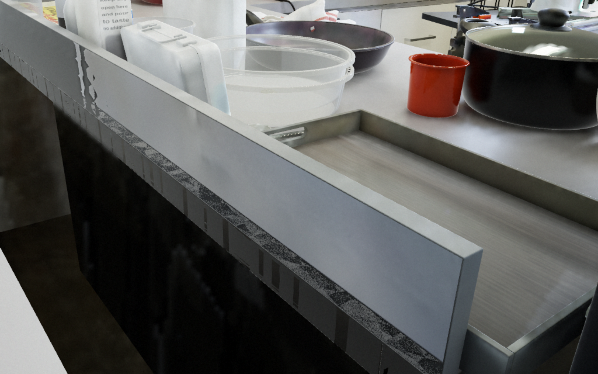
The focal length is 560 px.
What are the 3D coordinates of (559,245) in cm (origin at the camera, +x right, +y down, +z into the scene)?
(24.1, 5.4, 52.1)

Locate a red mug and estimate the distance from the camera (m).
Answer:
[435, 86], 0.838 m

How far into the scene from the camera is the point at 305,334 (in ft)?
2.585

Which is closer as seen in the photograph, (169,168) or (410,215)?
(410,215)

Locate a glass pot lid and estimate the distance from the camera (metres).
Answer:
[552,41], 0.803 metres

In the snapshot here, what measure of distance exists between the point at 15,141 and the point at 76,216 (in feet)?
2.244

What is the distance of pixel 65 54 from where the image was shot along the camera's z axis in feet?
2.808

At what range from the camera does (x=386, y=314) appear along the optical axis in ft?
1.382

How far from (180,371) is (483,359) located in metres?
1.032

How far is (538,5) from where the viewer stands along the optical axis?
1.328 metres

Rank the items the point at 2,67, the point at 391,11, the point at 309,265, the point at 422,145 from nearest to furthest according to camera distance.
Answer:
1. the point at 309,265
2. the point at 422,145
3. the point at 2,67
4. the point at 391,11

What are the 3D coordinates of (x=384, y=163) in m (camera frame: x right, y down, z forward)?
(0.103, -0.028, 0.681)

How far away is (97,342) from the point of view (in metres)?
1.706

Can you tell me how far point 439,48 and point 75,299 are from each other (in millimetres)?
1850

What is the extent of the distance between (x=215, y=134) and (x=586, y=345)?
1.284ft

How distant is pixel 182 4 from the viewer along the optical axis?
95.3 cm

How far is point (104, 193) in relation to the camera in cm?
141.0

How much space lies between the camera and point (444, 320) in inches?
14.73

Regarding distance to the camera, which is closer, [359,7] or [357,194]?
[357,194]
